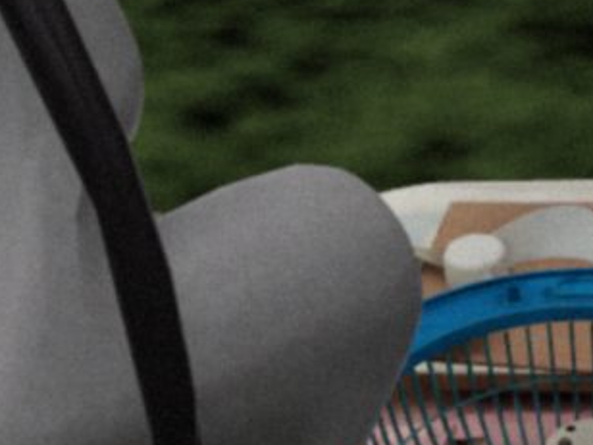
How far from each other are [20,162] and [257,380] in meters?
0.132

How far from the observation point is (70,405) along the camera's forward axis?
3.753 ft

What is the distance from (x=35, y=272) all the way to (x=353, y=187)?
16.7 centimetres

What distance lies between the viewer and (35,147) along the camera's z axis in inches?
46.13

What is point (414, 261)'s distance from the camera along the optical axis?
4.138 feet

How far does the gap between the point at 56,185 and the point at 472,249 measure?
80.7 cm

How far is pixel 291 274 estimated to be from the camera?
1.214 m

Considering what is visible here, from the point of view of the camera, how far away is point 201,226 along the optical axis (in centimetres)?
122.1

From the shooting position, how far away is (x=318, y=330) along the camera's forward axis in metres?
1.216

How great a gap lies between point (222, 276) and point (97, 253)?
0.187 ft

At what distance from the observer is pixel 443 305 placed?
175.5cm

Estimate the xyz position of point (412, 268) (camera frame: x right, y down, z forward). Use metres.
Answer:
(0.050, 0.020, 1.258)

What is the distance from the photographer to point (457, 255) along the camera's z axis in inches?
76.57

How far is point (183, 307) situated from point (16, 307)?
0.241 feet

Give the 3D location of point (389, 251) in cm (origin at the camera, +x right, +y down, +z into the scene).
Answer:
(4.0, 1.2, 124.8)

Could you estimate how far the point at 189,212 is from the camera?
48.58 inches

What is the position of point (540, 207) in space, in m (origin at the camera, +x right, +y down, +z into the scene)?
(0.167, -0.010, 2.021)

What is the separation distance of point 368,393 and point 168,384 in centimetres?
19.7
